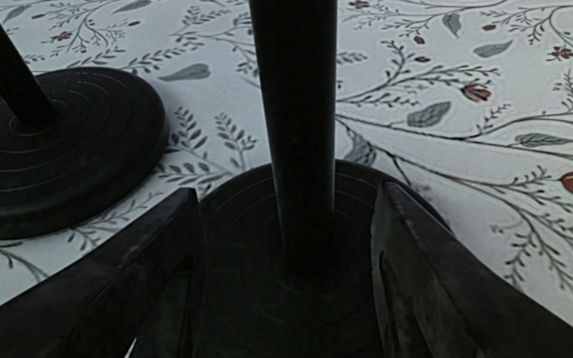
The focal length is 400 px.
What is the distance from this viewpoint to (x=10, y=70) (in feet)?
0.574

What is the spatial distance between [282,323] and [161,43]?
23.0 centimetres

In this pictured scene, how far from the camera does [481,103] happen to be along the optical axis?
0.217 m

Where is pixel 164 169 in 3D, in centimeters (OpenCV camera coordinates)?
(-6.0, -0.5, 20.2)

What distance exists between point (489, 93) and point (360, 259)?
14.6 centimetres

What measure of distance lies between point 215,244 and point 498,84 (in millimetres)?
186

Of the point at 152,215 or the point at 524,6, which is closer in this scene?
the point at 152,215

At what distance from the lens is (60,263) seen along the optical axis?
0.171 m

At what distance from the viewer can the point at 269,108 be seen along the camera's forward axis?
0.275 ft

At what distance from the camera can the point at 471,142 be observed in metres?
0.198

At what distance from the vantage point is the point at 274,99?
0.081 m

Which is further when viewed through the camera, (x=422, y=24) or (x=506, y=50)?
(x=422, y=24)

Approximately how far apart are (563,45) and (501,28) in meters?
0.040

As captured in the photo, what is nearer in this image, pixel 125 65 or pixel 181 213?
pixel 181 213

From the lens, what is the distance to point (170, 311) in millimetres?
77

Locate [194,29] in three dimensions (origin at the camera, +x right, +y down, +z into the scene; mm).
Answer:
(-67, -109, 295)

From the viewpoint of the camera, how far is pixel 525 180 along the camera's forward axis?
0.588ft
